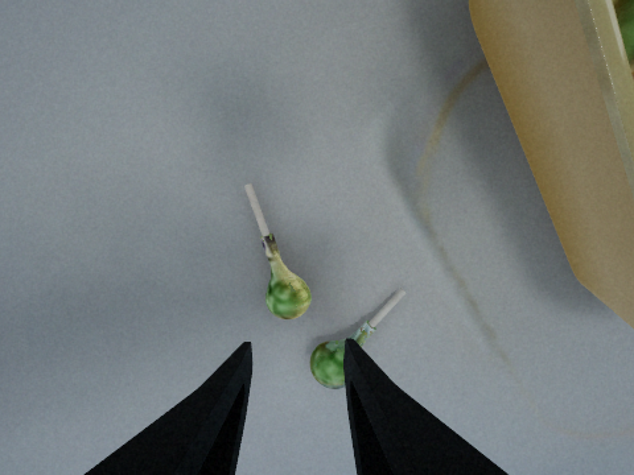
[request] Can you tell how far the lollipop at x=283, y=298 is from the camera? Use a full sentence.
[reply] Looking through the camera, the lollipop at x=283, y=298 is about 14.6 cm away.
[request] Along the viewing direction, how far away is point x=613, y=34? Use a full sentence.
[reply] The estimated depth of point x=613, y=34 from the camera is 6.7 cm.
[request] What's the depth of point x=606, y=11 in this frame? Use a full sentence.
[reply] The camera's distance to point x=606, y=11 comes out to 6.5 cm.
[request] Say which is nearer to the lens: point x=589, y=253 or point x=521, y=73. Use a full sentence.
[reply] Looking at point x=589, y=253 and point x=521, y=73, the camera sits closer to point x=521, y=73.
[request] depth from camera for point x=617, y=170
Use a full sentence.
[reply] Point x=617, y=170 has a depth from the camera of 8.6 cm.
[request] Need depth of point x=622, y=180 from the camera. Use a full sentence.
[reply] From the viewpoint of this photo, point x=622, y=180 is 8.6 cm away.
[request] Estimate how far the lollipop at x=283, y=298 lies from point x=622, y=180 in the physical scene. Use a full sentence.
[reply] The actual distance between point x=622, y=180 and the lollipop at x=283, y=298 is close to 13.6 cm.
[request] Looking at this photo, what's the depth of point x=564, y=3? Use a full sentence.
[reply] In camera coordinates, point x=564, y=3 has a depth of 7.2 cm.
